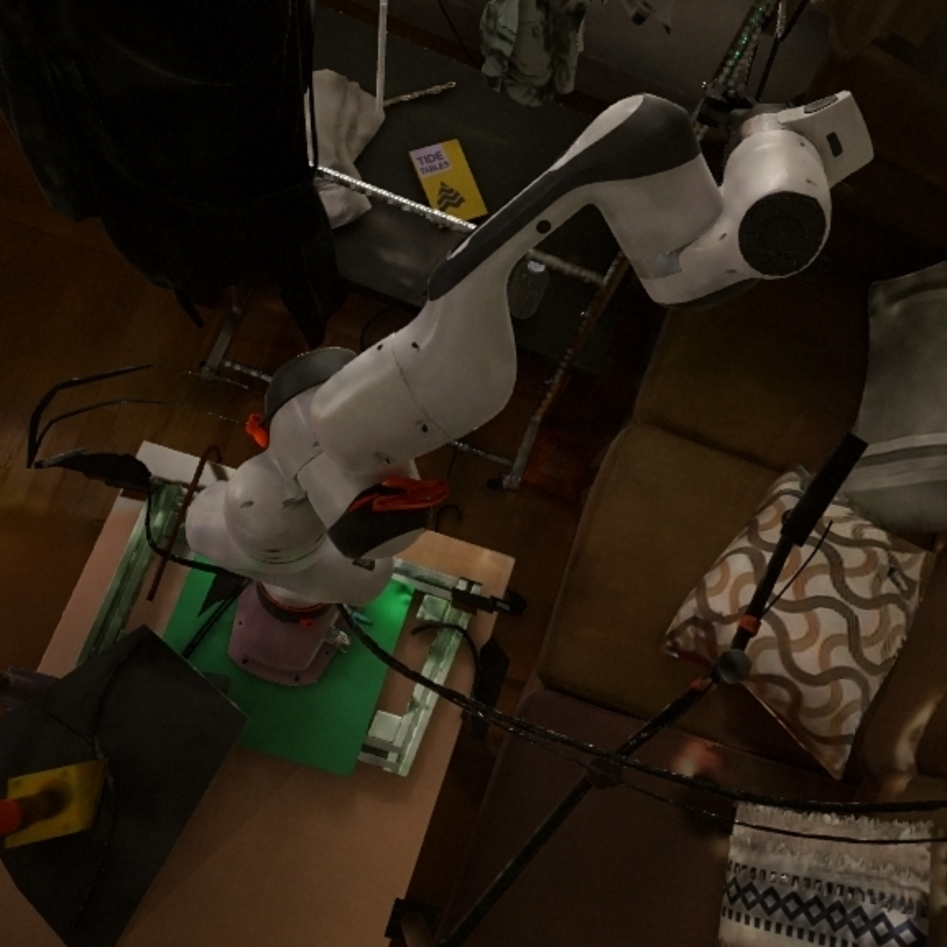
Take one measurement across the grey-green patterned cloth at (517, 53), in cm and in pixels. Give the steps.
Actual size ≈ 11.6 cm
Edge pixels: (481, 53), (578, 53)
Size in the image = 578 - 481 = 97 px
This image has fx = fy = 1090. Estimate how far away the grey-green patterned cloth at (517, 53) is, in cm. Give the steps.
Depth = focal length · actual size / size in the image = 1090 · 11.6 / 97 = 130.4 cm
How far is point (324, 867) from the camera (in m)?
1.61
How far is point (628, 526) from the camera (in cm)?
215.0
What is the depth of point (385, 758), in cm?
165.0
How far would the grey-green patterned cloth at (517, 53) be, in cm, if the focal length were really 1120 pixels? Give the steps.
Depth = focal length · actual size / size in the image = 1120 · 11.6 / 97 = 133.9 cm
